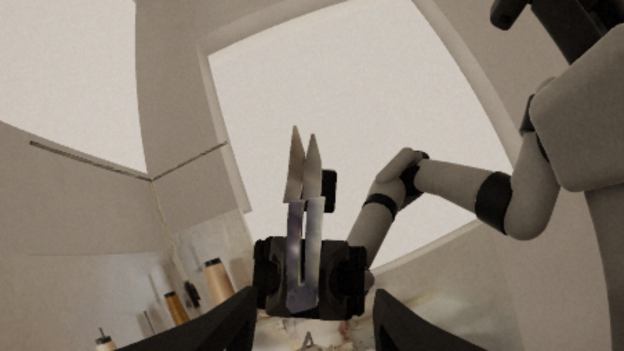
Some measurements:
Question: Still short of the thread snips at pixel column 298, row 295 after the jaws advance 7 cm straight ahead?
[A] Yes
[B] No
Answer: B

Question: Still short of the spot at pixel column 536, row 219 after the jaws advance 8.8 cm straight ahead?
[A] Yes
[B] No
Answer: A

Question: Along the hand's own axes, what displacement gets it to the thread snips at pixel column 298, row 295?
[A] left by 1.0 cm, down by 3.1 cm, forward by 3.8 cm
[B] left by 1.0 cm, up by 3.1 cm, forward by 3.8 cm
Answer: A

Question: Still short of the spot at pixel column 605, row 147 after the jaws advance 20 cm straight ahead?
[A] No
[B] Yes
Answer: A

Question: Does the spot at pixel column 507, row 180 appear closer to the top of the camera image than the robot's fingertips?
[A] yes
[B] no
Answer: A

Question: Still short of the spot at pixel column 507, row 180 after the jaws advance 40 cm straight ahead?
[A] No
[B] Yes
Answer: A

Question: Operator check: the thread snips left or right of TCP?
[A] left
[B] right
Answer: A

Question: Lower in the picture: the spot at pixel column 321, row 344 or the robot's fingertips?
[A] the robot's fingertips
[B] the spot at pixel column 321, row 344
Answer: B

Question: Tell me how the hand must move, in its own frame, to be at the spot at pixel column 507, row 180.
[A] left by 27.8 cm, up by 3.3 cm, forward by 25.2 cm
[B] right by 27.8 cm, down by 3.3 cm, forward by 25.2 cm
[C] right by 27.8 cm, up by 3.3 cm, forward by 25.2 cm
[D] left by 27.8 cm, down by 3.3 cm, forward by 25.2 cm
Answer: B

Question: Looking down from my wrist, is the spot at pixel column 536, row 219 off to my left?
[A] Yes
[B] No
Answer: B

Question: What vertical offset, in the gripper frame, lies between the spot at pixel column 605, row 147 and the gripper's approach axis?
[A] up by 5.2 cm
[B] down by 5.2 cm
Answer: A

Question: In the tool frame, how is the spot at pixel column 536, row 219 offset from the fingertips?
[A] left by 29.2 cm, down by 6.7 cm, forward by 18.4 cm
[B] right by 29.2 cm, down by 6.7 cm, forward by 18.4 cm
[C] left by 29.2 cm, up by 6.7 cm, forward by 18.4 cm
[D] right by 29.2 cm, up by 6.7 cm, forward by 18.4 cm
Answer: B

